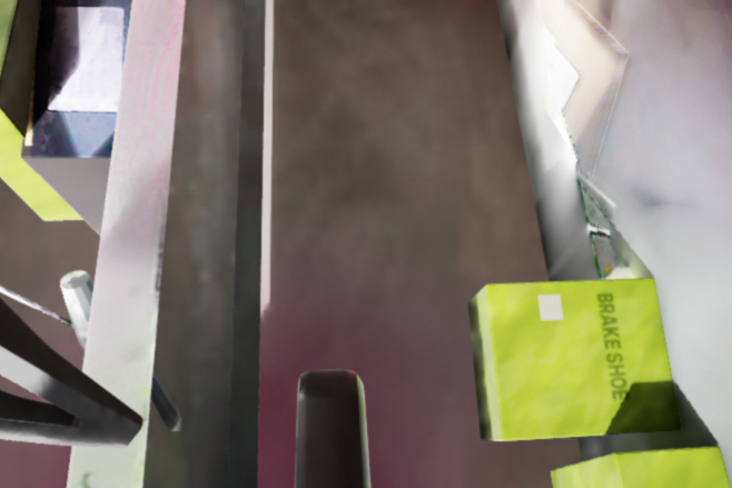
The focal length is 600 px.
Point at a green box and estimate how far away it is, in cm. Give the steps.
Location: (571, 378)
Opposite edges: (473, 363), (667, 351)
Size in the image = √((667 - 473)² + (363 - 351)²) = 194 px
Actual size ≈ 15.1 cm
Distance = focal length · actual size / size in the image = 600 · 15.1 / 194 = 46.7 cm
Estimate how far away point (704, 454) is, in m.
0.41
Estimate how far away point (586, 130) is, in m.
0.58
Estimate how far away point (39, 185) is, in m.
0.40
